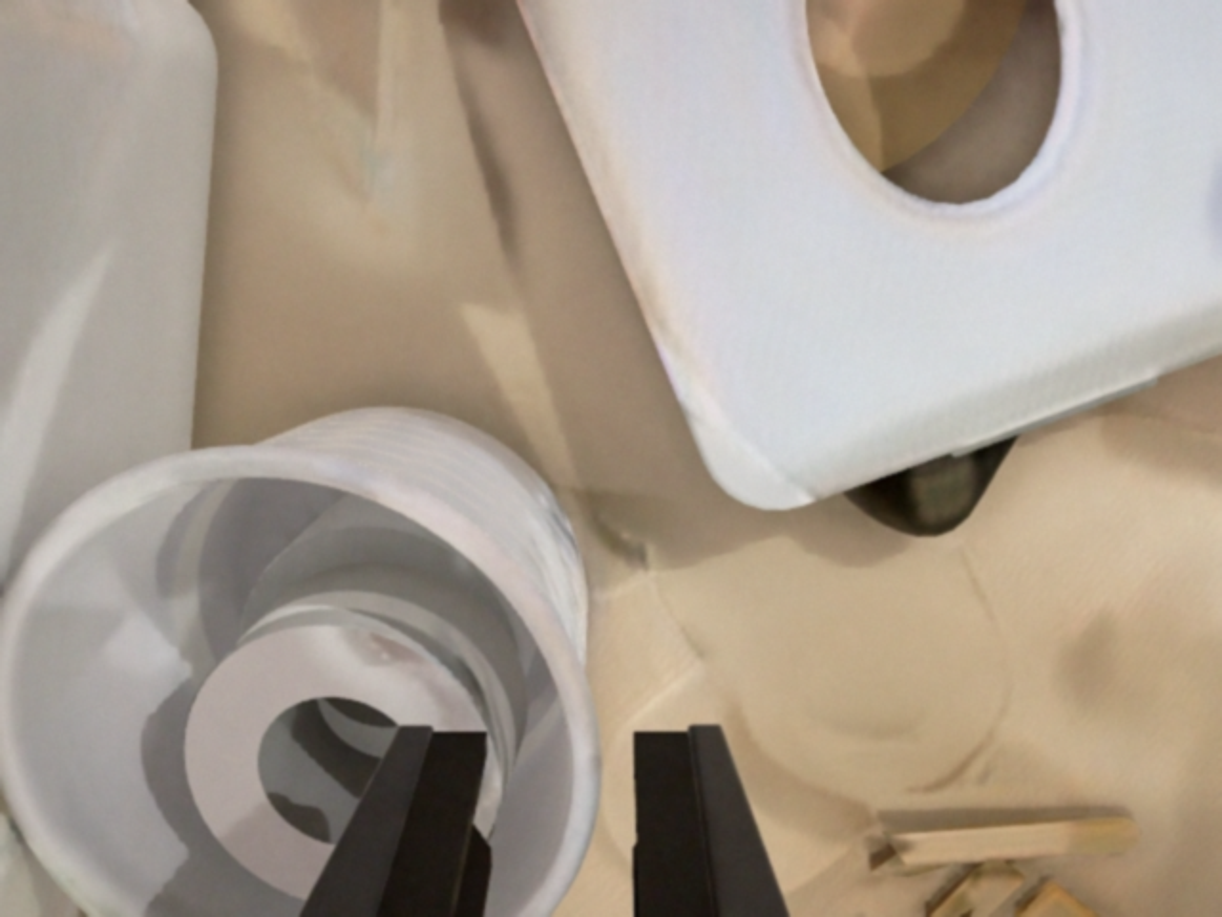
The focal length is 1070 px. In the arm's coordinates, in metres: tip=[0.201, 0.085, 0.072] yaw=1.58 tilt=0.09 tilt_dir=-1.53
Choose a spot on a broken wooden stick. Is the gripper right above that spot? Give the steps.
Broken wooden stick: at (1117, 837)
Where the gripper would land: (572, 756)
Offset right in the picture ≈ 0.108 m
Offset up in the picture ≈ -0.053 m
Picture right, in the arm's axes = (cos(yaw), sin(yaw)) = (cos(1.58), sin(1.58)) = (-0.009, 1.000)
Picture up, in the arm's axes = (-sin(yaw), cos(yaw)) = (-1.000, -0.009)
Move = offset right * picture right + offset up * picture up = 0.108 * (-0.009, 1.000) + (-0.053) * (-1.000, -0.009) = (0.052, 0.108) m
Target = tip + move = (0.201, 0.085) + (0.052, 0.108) = (0.253, 0.193) m
Distance to move = sqrt(0.052^2 + 0.108^2) = 0.120 m
Lined up (within 0.02 m)? 0.120 >= 0.02, so no
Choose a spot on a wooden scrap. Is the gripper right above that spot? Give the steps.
Wooden scrap: at (993, 875)
Where the gripper would land: (572, 756)
Offset right in the picture ≈ 0.083 m
Offset up in the picture ≈ -0.065 m
Picture right, in the arm's axes = (cos(yaw), sin(yaw)) = (cos(1.58), sin(1.58)) = (-0.009, 1.000)
Picture up, in the arm's axes = (-sin(yaw), cos(yaw)) = (-1.000, -0.009)
Move = offset right * picture right + offset up * picture up = 0.083 * (-0.009, 1.000) + (-0.065) * (-1.000, -0.009) = (0.064, 0.084) m
Target = tip + move = (0.201, 0.085) + (0.064, 0.084) = (0.265, 0.169) m
Distance to move = sqrt(0.064^2 + 0.084^2) = 0.106 m
Lined up (within 0.02 m)? 0.106 >= 0.02, so no
